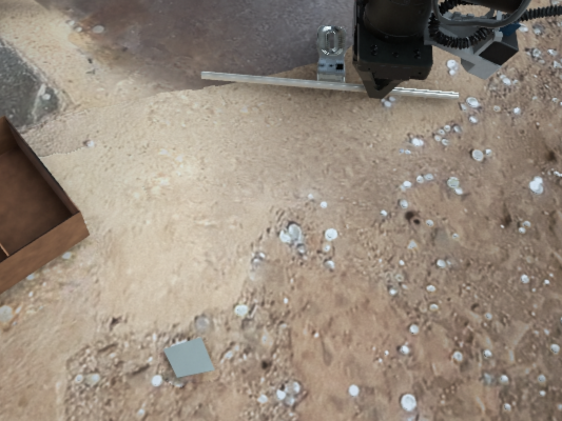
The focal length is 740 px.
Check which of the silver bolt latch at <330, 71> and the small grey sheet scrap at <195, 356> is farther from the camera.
the silver bolt latch
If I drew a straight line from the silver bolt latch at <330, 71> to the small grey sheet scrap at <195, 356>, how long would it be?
324 mm
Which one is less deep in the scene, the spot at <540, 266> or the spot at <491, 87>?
the spot at <540, 266>
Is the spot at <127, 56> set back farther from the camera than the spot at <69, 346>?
yes
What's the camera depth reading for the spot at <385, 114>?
746 mm
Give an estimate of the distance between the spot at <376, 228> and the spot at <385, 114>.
133 mm
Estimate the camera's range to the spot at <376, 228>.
680 mm
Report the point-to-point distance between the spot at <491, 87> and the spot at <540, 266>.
214 mm
